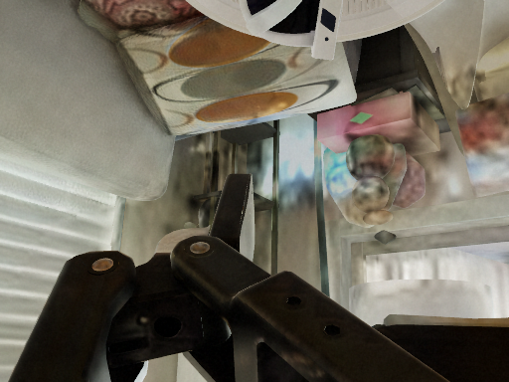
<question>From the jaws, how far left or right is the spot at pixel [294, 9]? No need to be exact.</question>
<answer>Left by 3 cm.</answer>
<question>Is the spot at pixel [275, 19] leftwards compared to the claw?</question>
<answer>Yes.</answer>
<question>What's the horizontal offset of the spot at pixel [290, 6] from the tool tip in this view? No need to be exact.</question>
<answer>Left by 3 cm.</answer>
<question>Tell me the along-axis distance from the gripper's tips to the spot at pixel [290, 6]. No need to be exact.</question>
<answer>9 cm.</answer>
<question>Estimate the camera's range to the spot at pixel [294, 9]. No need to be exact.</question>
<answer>24 cm.</answer>
